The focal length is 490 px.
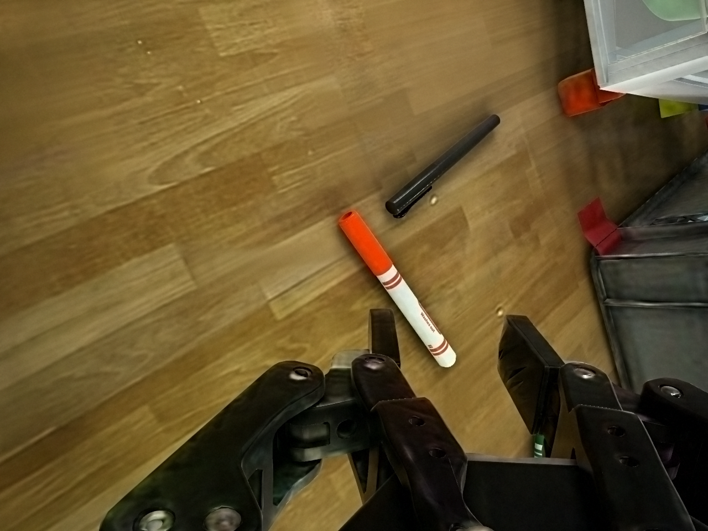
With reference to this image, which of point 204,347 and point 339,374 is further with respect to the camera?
point 204,347

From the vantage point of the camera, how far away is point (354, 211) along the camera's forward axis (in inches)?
12.06

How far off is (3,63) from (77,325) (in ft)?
0.398

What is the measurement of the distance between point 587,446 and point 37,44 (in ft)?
0.875

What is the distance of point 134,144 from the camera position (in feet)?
0.805

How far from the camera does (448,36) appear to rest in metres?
0.372

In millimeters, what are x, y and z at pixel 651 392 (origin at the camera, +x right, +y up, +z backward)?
(70, -30, -115)

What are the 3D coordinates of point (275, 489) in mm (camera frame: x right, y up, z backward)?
(-18, -51, -110)

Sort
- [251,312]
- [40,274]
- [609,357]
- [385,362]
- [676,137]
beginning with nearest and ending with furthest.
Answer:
[385,362], [40,274], [251,312], [609,357], [676,137]

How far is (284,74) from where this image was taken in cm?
29.3

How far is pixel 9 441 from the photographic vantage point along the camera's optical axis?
0.215m

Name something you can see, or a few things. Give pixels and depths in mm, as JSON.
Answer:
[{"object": "red block", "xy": [572, 99], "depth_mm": 443}, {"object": "red tape", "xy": [592, 222], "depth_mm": 483}, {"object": "black pen", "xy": [454, 150], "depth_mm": 360}]

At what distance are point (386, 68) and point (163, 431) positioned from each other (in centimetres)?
26.8

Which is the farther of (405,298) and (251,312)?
(405,298)

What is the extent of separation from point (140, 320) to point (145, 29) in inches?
5.87

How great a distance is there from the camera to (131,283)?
0.800ft

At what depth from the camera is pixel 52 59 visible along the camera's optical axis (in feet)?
0.741

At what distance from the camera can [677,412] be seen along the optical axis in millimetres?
109
